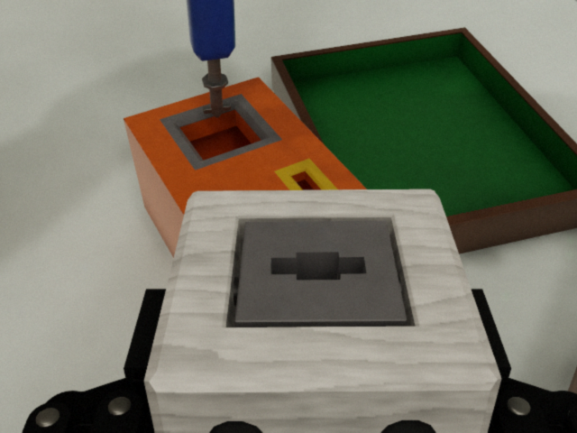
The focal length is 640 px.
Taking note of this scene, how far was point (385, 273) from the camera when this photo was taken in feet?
0.33

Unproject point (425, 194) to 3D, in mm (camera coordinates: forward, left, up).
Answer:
(119, -25, 4)

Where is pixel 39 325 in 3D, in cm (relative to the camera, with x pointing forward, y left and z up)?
(29.9, 11.6, -5.1)

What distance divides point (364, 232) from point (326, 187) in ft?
0.54

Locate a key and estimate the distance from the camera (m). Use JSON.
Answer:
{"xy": [204, 28], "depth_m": 0.258}

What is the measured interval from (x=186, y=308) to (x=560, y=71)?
0.42m

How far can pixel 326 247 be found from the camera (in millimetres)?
107

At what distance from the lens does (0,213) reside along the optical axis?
354mm

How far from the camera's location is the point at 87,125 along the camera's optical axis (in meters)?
0.41

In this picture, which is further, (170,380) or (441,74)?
(441,74)

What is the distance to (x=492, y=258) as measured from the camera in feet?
1.06

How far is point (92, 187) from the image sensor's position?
1.208 ft

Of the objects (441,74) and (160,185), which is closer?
(160,185)

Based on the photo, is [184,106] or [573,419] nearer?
[573,419]

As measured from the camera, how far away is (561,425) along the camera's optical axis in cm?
9.9

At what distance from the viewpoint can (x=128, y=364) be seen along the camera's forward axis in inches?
4.12

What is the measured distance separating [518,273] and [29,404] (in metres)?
0.23

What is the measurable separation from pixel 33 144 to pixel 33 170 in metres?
0.03
